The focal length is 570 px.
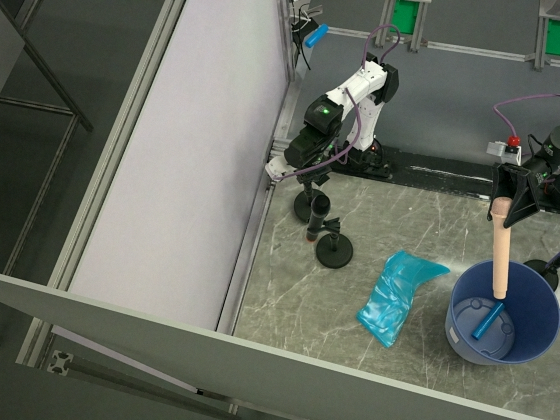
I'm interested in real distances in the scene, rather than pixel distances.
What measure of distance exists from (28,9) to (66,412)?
1.64m

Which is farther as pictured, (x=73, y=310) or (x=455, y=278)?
(x=455, y=278)

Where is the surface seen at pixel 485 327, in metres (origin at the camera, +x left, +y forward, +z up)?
(-0.568, 1.581, -0.324)

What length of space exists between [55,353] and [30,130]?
7.870 feet

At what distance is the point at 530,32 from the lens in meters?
2.90

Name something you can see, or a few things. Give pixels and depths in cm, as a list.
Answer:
- black stand (341, 254): 171.1 cm
- blue trash bag (396, 307): 164.9 cm
- black microphone (320, 208): 139.4 cm

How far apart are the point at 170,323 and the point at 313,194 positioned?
1.32m

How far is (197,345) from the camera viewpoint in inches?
21.52

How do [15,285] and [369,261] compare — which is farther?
[369,261]

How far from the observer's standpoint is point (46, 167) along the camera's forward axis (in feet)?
9.27

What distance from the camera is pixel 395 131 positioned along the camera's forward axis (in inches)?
73.77

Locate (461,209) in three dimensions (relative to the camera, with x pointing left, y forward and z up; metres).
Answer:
(-0.557, 1.755, 0.002)

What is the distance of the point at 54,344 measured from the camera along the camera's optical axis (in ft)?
8.12

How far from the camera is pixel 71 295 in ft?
1.57

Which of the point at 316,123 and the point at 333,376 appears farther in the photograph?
the point at 316,123

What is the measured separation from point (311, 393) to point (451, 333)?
0.87m

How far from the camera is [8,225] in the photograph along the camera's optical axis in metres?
2.72

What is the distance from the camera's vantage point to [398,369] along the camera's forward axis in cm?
158.8
